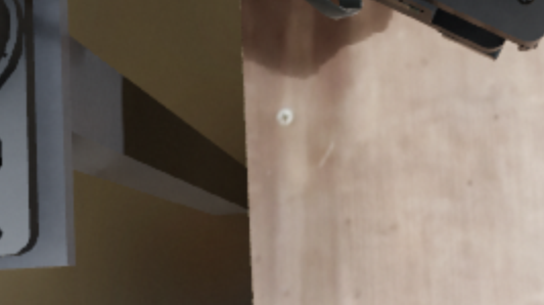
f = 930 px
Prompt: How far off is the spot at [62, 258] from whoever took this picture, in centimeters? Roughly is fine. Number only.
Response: 44

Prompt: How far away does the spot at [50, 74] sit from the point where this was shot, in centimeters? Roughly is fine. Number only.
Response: 45

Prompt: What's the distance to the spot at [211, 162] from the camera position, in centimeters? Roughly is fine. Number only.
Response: 97

